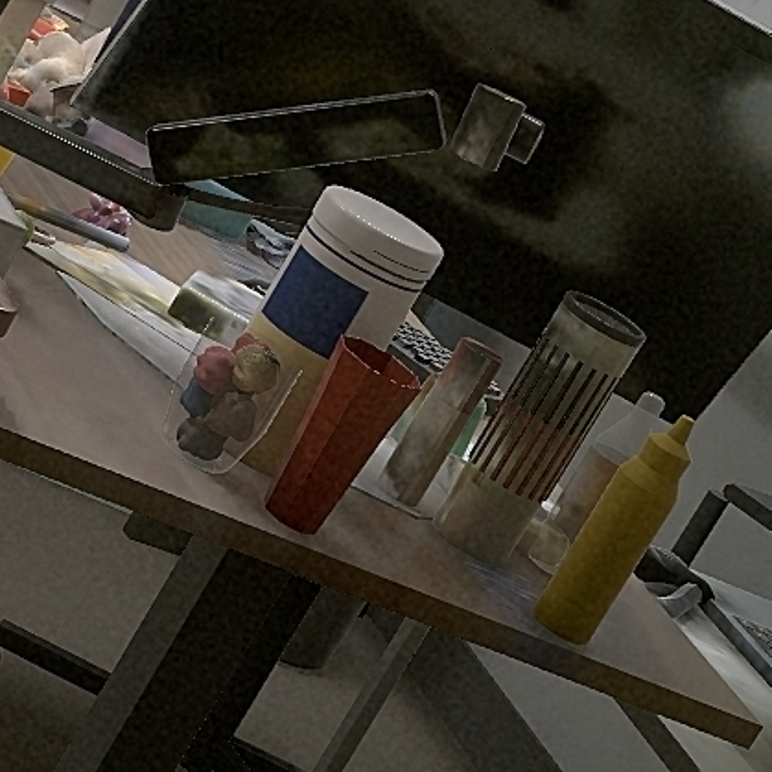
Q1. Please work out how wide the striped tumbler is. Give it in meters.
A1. 0.08 meters

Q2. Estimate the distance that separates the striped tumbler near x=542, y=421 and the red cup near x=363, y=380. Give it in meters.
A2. 0.27 meters

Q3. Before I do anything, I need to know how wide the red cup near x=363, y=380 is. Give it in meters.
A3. 0.06 meters

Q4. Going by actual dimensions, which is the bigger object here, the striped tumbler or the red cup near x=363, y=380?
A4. The striped tumbler

